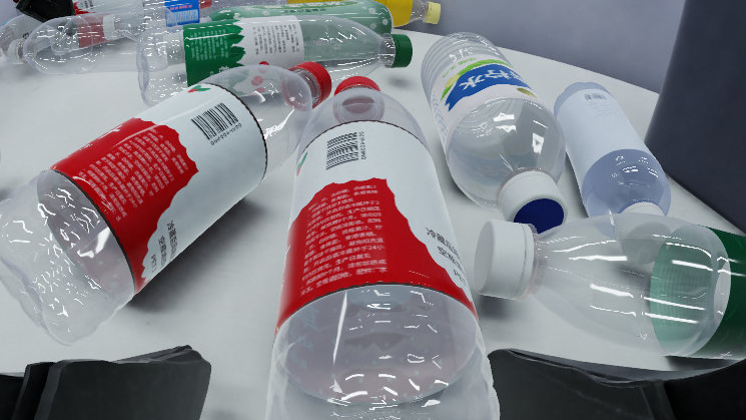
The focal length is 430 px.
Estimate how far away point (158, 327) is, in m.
0.167
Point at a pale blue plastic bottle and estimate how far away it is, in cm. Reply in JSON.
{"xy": [605, 160], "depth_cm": 21.0}
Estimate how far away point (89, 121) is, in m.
0.296
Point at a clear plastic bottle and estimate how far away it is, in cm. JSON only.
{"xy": [89, 40], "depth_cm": 32.9}
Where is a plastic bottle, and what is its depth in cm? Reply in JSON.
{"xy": [347, 336], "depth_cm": 9.5}
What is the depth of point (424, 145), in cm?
17.7
